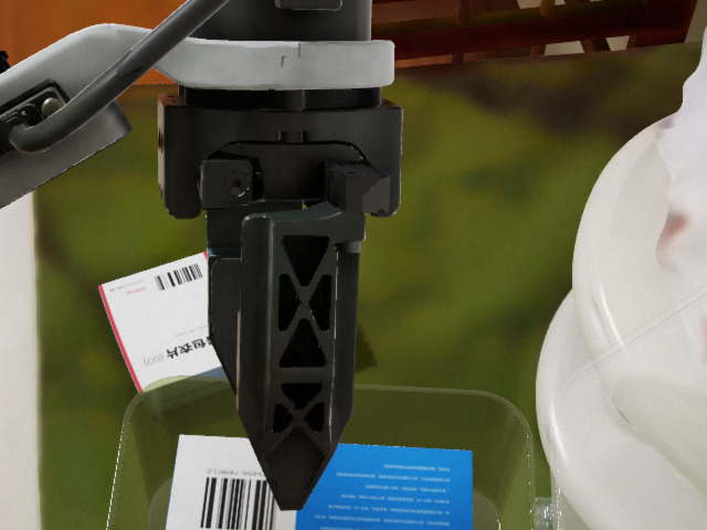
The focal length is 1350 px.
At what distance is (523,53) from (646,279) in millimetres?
659

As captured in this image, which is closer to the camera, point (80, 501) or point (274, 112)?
point (274, 112)

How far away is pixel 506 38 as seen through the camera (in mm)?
847

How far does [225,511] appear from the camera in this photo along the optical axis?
556 millimetres

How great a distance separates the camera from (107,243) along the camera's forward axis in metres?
0.72

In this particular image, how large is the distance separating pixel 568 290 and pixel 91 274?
252 millimetres

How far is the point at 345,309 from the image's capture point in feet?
1.09

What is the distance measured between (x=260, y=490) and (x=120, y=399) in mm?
134

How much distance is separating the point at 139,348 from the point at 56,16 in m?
1.31

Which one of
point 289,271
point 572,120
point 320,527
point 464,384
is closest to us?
point 289,271

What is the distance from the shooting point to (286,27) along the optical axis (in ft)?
1.09

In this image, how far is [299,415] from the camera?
331 millimetres

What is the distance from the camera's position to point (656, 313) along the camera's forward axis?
566 mm

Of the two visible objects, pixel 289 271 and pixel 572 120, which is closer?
pixel 289 271

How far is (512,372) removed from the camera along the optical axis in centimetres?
68.5

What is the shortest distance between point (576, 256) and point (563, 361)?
9.5 centimetres

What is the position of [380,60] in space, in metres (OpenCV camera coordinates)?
(0.007, -0.052, 0.344)

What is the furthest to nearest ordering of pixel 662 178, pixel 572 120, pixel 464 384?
pixel 572 120, pixel 464 384, pixel 662 178

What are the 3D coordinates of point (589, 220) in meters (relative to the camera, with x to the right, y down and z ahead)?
(0.105, -0.020, 0.599)

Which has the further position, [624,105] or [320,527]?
[624,105]

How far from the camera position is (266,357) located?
32.9 cm

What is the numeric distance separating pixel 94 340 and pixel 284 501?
14.31 inches

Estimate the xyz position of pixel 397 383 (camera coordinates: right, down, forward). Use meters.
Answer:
(0.022, 0.060, 0.679)
